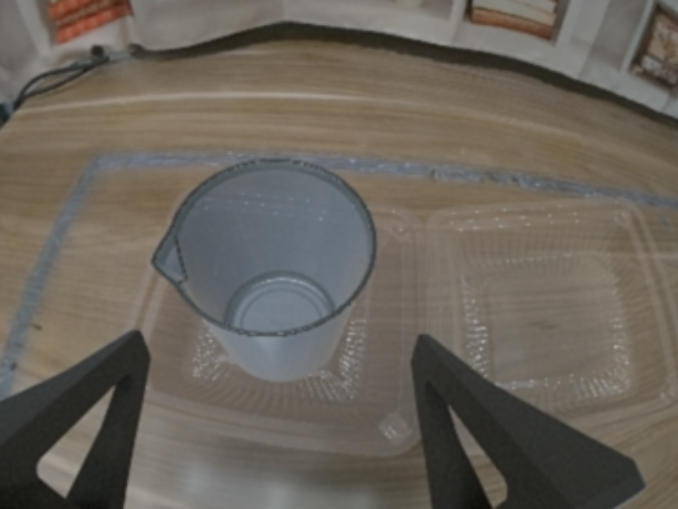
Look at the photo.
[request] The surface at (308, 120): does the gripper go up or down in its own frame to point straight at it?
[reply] It's up in the gripper's frame.
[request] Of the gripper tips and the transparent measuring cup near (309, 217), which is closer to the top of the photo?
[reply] The transparent measuring cup near (309, 217) is closer to the top edge than the gripper tips.
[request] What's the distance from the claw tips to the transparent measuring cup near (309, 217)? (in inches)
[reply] 2.8 inches away.
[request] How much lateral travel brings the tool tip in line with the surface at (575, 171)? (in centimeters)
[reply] From here, 29.4 centimeters to the right.
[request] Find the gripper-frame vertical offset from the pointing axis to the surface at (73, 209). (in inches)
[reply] It's 0.7 inches down in the gripper's frame.
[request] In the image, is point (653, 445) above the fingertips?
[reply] No.
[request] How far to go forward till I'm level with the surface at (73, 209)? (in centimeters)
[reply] 15.1 centimeters along the approach axis.
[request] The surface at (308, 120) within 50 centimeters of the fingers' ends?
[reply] yes
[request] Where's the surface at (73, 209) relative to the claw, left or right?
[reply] Left.
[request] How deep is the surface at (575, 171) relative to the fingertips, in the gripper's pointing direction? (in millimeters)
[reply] 203 millimeters ahead.
